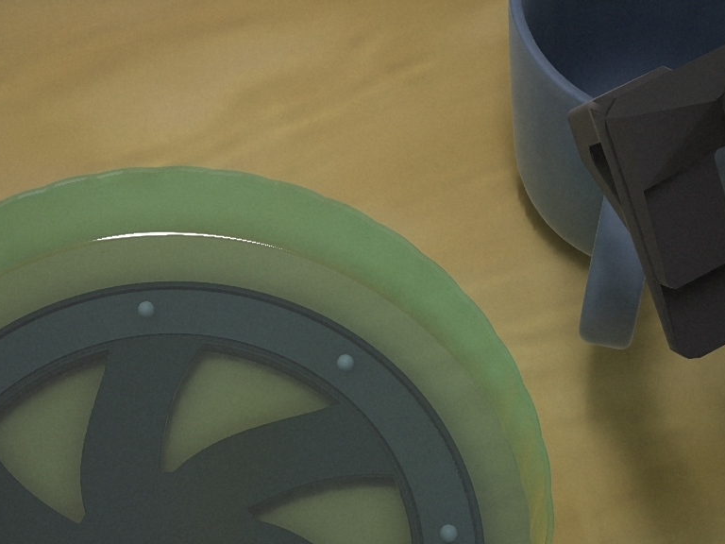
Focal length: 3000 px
Please tell me the depth of the surface at x=311, y=179 as seen from the camera. Looks like 34.9 in.
If you measured straight from the surface at x=677, y=329 to the surface at x=162, y=160 with a ruler, what would you get? 9.6 in or so.
What depth does the camera see the surface at x=297, y=99 at? Around 35.5 in.
The surface at x=604, y=200 is how far from the camera? It's roughly 31.1 in from the lens.
Which is the closer of the two, the surface at x=617, y=101 or the surface at x=162, y=160? It looks like the surface at x=617, y=101 is nearer.
